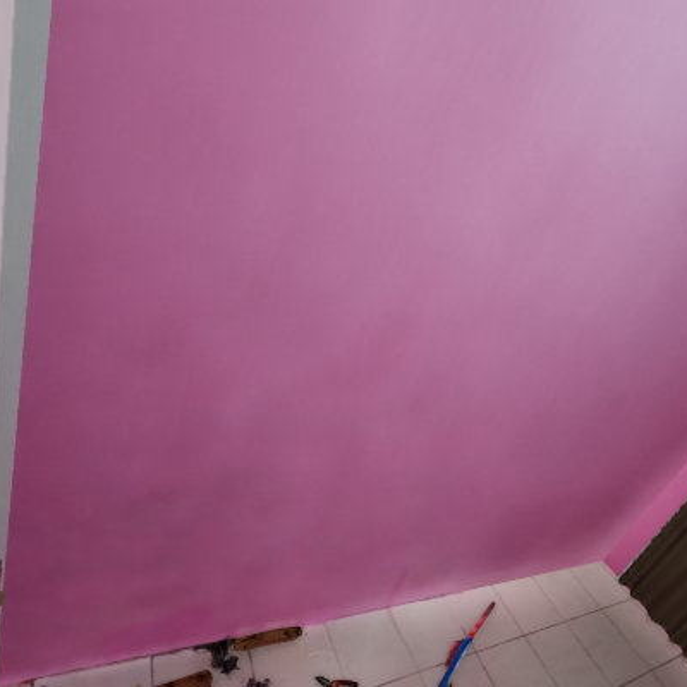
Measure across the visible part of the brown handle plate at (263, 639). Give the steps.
Actual size: about 25.1 cm
Opposite edges: (233, 645), (301, 631)
Apparent size = sqrt((301 - 233)^2 + (645 - 631)^2) = 69 px
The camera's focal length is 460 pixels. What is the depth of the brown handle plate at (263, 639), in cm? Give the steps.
Depth = focal length * actual size / apparent size = 460 * 25.1 / 69 = 167.3 cm
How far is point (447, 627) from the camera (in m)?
1.940
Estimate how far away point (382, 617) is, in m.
1.866
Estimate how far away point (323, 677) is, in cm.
157.3
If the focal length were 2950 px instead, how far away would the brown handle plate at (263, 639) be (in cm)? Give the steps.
Depth = focal length * actual size / apparent size = 2950 * 25.1 / 69 = 1073.1 cm
